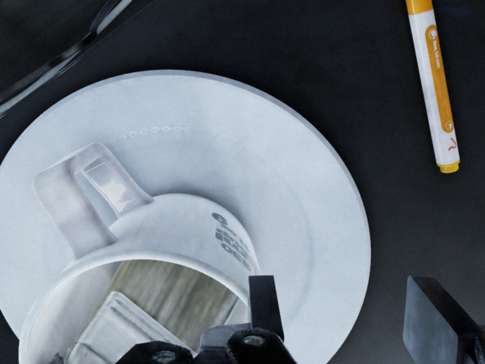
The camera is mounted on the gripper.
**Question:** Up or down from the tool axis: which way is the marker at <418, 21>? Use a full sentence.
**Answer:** For pointing at the marker at <418, 21>, the required vertical shift in the end effector's frame is up.

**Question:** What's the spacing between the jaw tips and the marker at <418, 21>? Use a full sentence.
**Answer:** The gap from the gripper tips to the marker at <418, 21> is around 13.7 cm.

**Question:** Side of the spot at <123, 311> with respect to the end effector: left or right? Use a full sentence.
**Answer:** To reach the spot at <123, 311>, the hand has to go left.

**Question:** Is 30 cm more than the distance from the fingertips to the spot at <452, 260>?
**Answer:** Yep.

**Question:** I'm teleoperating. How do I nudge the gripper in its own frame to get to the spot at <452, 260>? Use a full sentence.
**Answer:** The hand-frame displacement from the fingertips to the spot at <452, 260> is 8.2 cm right, 3.2 cm down and 11.6 cm forward.

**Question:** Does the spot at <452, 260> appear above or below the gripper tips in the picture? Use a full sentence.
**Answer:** In the picture, the spot at <452, 260> is above the gripper tips.

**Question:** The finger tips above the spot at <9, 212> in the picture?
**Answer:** Nope.

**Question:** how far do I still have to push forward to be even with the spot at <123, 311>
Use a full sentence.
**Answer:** Moving straight along its axis, the tool tip reaches the level of the spot at <123, 311> after 6.0 cm.

